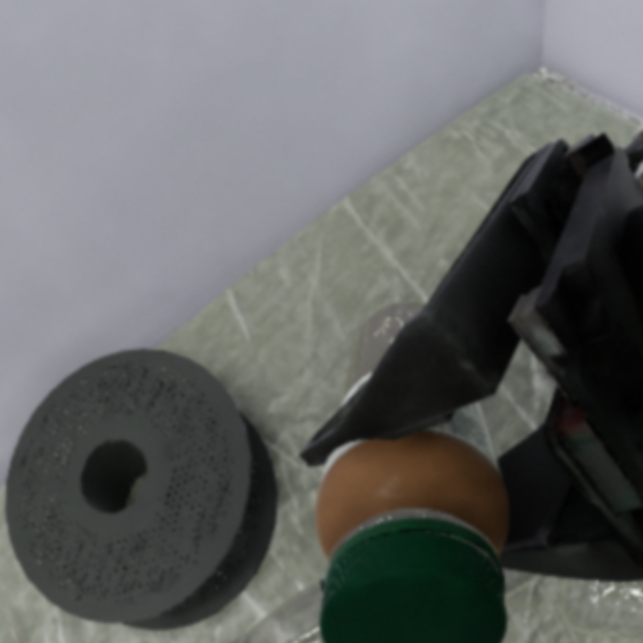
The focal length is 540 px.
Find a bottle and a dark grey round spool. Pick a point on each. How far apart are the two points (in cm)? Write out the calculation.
Bottle: pixel (452, 460), depth ≈ 12.3 cm
Dark grey round spool: pixel (173, 444), depth ≈ 32.9 cm
Offset across the image ≈ 16.0 cm
Depth offset = 32.9 − 12.3 = 20.6 cm
Straight-line distance = √(offset across the image² + depth offset²) = √(16.0² + 20.6²) = 26.1 cm
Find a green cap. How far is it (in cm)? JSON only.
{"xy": [403, 603], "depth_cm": 9.4}
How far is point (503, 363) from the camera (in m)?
0.108
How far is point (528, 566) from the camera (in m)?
0.134
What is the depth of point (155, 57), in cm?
32.5
